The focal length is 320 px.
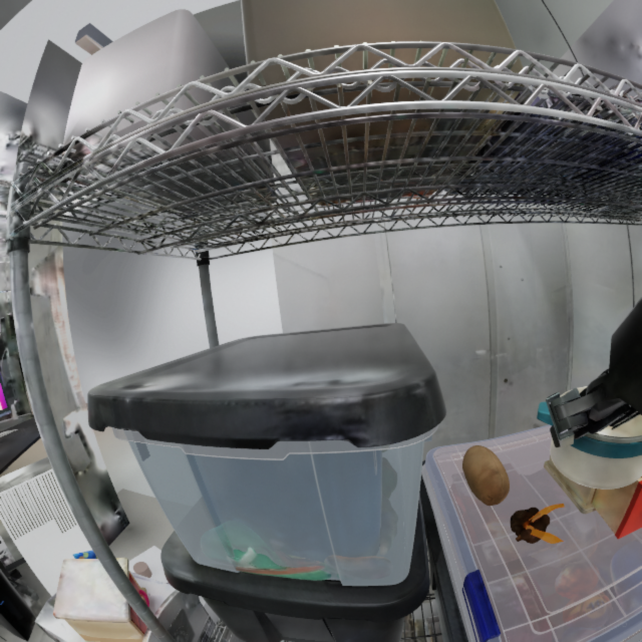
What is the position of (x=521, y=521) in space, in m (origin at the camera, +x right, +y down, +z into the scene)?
(0.258, 0.258, 0.294)

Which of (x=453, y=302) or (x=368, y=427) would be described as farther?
(x=453, y=302)

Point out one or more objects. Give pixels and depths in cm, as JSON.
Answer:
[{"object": "small plush bear", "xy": [534, 531], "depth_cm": 26.6}, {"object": "dark lid", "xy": [366, 397], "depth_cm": 23.3}, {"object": "light brown oval toy", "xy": [482, 474], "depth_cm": 38.2}]

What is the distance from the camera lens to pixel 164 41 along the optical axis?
19.5cm

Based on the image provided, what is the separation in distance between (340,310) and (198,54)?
1111 mm

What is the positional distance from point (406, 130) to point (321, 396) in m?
0.29

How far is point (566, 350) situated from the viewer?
1.21 metres

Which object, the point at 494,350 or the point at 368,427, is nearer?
the point at 368,427

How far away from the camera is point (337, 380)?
0.981ft

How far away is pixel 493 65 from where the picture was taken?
0.17 m

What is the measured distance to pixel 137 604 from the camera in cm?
27.9

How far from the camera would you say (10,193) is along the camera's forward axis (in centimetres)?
21.6

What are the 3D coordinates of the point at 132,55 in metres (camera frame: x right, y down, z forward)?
(-0.190, -0.268, 0.200)

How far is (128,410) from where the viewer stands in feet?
0.92

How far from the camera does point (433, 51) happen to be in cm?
15.2

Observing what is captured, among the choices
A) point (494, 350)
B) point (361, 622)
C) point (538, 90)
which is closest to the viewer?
point (538, 90)

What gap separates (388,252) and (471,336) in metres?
0.51

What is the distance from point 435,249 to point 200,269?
3.067 feet
